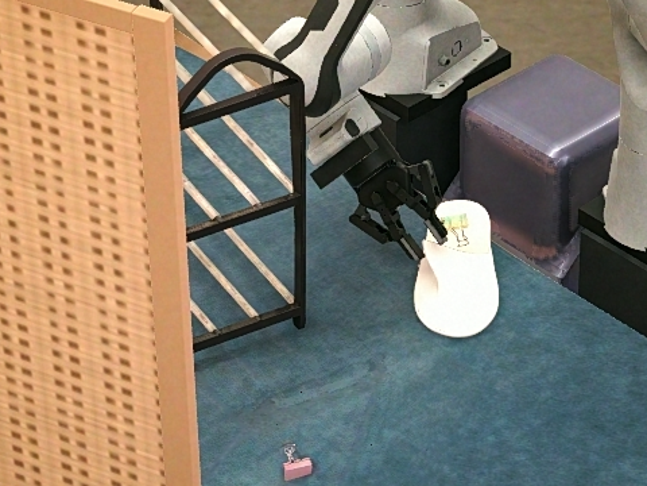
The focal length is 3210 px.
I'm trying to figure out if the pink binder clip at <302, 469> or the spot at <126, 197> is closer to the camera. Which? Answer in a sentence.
From the camera's viewpoint, the closer of the pink binder clip at <302, 469> and the spot at <126, 197> is the spot at <126, 197>.
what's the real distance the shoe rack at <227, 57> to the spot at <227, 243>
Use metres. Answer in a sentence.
The shoe rack at <227, 57> and the spot at <227, 243> are 0.49 metres apart.
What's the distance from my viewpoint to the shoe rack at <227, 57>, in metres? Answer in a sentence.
As far as I can tell, the shoe rack at <227, 57> is 3.85 metres from the camera.
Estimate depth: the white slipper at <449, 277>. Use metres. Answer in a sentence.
The range from the camera to the white slipper at <449, 277> is 4.16 metres.
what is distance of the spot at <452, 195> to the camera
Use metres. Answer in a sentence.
The spot at <452, 195> lies at roughly 4.60 metres from the camera.
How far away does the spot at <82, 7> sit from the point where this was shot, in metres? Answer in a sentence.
The z-distance from the camera to the spot at <82, 7> is 3.02 metres.
